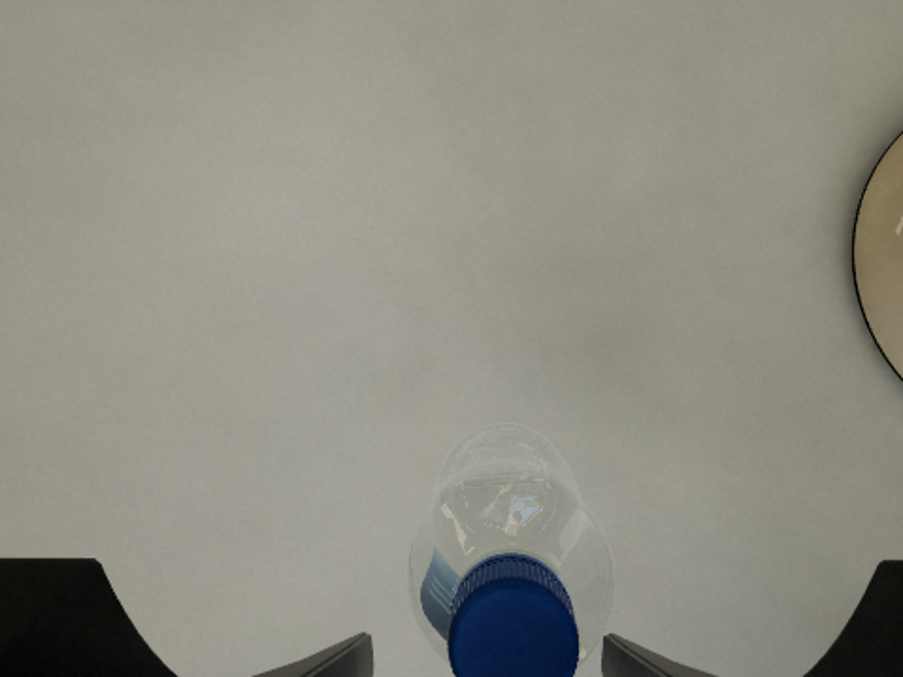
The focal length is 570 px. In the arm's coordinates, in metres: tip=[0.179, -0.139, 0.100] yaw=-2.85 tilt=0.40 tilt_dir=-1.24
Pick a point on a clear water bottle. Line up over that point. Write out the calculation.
Clear water bottle: pixel (468, 519)
Going straight down, the gripper lands at: (487, 634)
Gap right in the picture: about -0.005 m
Gap up in the picture: about 0.025 m
Picture right, in the arm's axes = (cos(yaw), sin(yaw)) = (cos(-2.85), sin(-2.85)) = (-0.958, -0.287)
Picture up, in the arm's axes = (-sin(yaw), cos(yaw)) = (0.287, -0.958)
Move = gap right * picture right + gap up * picture up = -0.005 * (-0.958, -0.287) + 0.025 * (0.287, -0.958) = (0.012, -0.023) m
Goal = tip + move = (0.179, -0.139) + (0.012, -0.023) = (0.191, -0.162) m
Distance to move = sqrt(0.012^2 + (-0.023)^2) = 0.026 m
Lined up before the move (within 0.02 m)? 0.026 >= 0.02, so no
